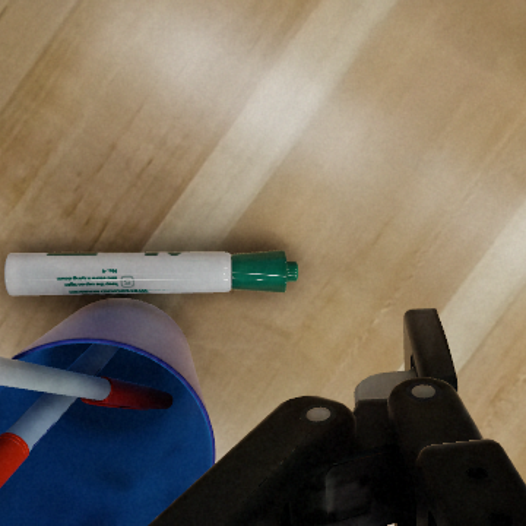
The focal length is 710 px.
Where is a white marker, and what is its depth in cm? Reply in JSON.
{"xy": [48, 278], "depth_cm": 29.1}
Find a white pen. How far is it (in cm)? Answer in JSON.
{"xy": [32, 380], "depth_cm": 21.8}
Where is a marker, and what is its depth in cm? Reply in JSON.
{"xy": [38, 420], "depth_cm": 24.4}
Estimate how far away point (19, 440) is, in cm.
23.5
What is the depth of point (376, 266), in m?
0.333
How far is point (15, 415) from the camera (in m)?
0.271
